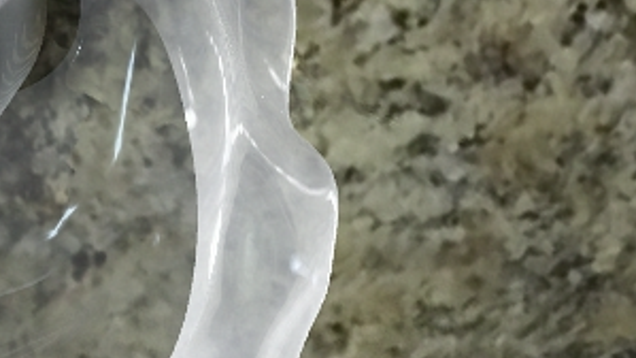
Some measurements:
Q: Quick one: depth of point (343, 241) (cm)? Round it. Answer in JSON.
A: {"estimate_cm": 40}
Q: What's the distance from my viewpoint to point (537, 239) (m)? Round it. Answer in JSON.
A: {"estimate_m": 0.40}
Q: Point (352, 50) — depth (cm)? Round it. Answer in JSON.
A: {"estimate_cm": 39}
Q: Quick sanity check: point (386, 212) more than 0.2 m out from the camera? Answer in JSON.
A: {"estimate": true}
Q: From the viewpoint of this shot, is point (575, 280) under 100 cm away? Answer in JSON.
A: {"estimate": true}
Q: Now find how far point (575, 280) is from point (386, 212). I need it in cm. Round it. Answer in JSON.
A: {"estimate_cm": 5}
